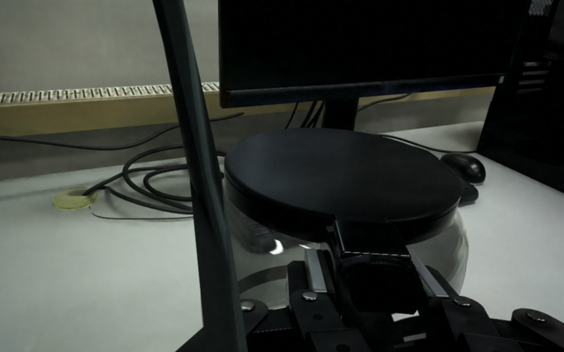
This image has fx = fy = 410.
Please determine how far apart the spot at (444, 11) and the spot at (316, 268) are. [inches] Roughly is fine.
about 25in

Quick one: depth of the spot at (150, 189), in inches? Roughly is fine.
about 26in

Measure how far the spot at (430, 308) and the spot at (150, 189) are from each other. [inches] Roughly is fine.
about 23in

